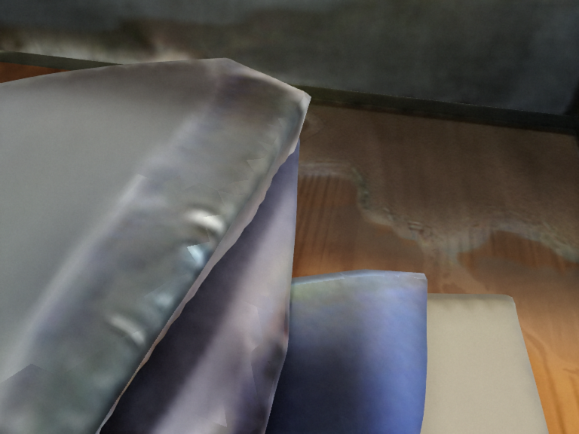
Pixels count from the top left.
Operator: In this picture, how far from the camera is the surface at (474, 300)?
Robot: 20.4 centimetres
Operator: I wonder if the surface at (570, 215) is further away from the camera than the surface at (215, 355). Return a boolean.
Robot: true
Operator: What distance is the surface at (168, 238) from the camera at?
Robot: 9.2 centimetres
